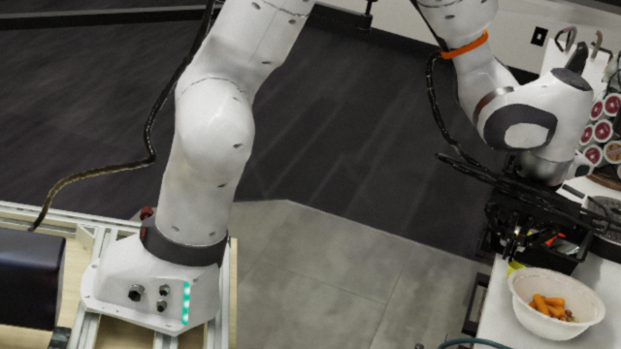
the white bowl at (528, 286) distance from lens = 1.6 metres
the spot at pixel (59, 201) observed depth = 3.2 metres
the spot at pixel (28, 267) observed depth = 1.2 metres
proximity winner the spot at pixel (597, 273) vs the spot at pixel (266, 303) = the spot at pixel (597, 273)
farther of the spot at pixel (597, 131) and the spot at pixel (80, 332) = the spot at pixel (597, 131)
